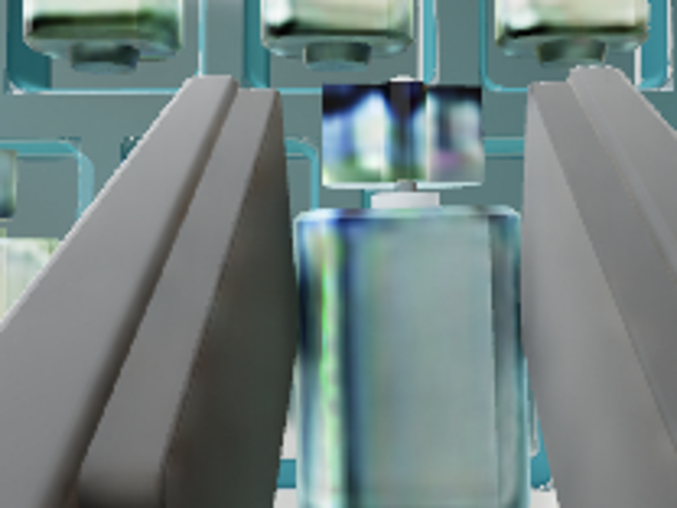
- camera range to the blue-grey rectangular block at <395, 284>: 7.3 centimeters
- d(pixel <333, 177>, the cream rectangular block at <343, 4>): 4.0 centimeters
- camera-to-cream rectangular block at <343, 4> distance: 11.1 centimeters
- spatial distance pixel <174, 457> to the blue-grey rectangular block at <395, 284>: 3.9 centimeters
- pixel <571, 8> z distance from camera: 10.9 centimeters
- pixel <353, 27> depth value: 11.1 centimeters
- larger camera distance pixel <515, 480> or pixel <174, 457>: Pixel <515, 480>
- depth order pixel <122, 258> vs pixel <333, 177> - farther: Pixel <333, 177>
